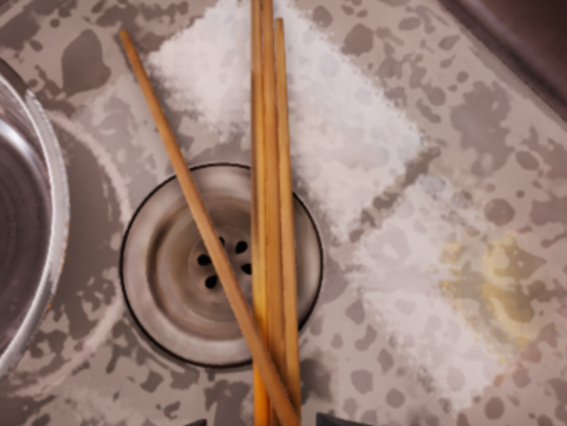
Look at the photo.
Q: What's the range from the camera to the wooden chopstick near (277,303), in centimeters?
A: The depth is 23.7 centimetres.
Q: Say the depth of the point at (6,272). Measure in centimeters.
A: 23.7 centimetres or so.
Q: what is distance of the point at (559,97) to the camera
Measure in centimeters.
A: Its depth is about 26.7 centimetres.
